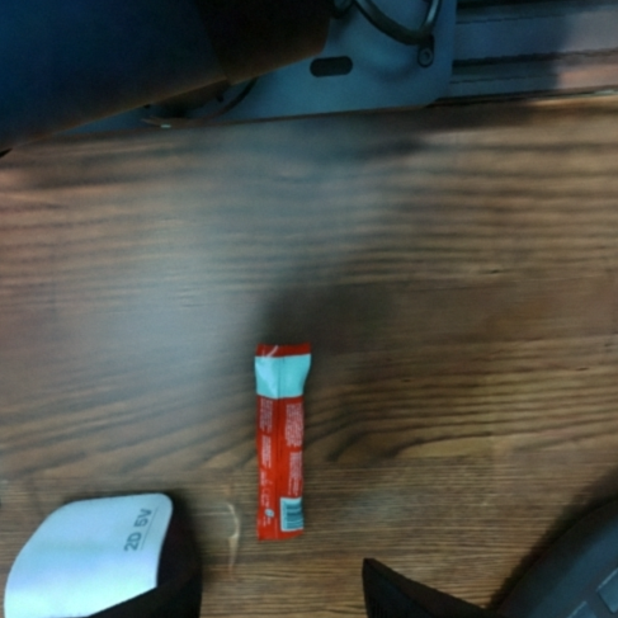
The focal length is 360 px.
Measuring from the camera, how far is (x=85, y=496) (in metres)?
0.239

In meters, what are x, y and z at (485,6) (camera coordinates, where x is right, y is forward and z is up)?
(0.070, 0.150, 0.121)

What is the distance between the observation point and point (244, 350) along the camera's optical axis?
8.23 inches

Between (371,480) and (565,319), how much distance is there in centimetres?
15.4

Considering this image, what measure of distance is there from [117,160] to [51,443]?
185 millimetres

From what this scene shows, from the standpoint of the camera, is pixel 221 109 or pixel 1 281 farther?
pixel 1 281

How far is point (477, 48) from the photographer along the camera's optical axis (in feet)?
0.490

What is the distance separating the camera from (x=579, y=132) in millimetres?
181

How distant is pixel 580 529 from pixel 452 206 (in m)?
0.231

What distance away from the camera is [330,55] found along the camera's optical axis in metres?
0.135

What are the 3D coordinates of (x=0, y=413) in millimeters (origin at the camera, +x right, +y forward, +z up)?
(-196, 215, -66)

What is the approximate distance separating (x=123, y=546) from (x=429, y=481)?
197 millimetres

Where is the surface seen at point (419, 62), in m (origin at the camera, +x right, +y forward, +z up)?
(0.040, 0.138, 0.091)

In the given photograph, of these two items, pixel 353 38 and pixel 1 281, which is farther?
pixel 1 281

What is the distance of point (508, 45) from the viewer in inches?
5.89

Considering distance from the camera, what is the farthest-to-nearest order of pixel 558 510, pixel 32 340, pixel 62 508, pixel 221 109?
pixel 558 510, pixel 62 508, pixel 32 340, pixel 221 109

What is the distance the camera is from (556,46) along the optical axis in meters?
0.151

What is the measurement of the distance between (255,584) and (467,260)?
0.282 m

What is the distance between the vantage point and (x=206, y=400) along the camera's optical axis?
0.219 m

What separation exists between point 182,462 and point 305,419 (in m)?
0.089

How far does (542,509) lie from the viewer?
0.850ft

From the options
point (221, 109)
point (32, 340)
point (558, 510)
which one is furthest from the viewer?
point (558, 510)

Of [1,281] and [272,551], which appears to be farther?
[272,551]
